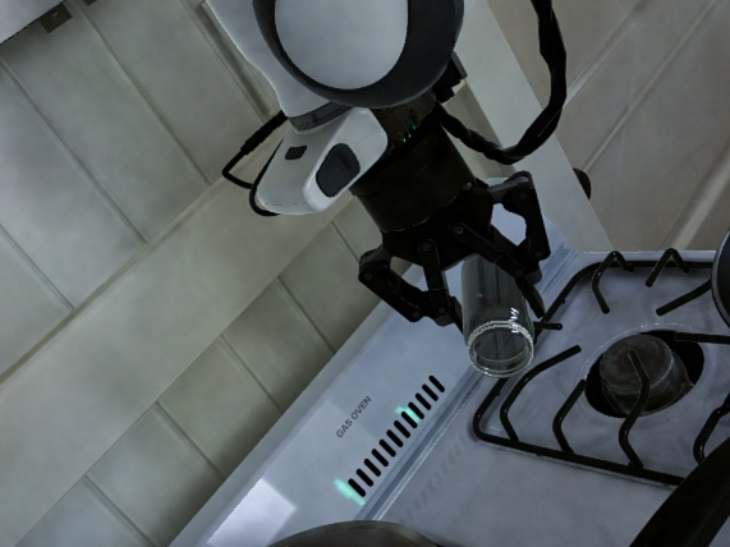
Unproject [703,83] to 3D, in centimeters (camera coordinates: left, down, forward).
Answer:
(-60.6, -34.0, 150.0)

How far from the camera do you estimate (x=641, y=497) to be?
588 mm

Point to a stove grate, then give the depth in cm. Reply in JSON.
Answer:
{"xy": [670, 479], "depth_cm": 58.6}

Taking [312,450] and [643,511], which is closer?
[643,511]

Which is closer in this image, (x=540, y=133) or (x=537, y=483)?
(x=540, y=133)

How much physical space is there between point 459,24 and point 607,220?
1005 millimetres

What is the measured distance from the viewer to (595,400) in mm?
807

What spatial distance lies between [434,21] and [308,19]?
0.055 meters

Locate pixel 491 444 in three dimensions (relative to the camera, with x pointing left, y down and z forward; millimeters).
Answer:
(-110, 148, 728)

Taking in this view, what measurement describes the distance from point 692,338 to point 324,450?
1.014 ft

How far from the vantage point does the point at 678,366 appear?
712 millimetres

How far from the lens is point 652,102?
55.12 inches

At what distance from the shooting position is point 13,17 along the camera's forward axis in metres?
0.556

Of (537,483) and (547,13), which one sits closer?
(547,13)

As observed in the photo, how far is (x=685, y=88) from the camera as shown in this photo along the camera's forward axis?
146.4cm

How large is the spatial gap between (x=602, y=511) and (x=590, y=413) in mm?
128

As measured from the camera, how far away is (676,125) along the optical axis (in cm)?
144.7

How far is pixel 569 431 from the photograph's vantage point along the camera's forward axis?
0.713 m
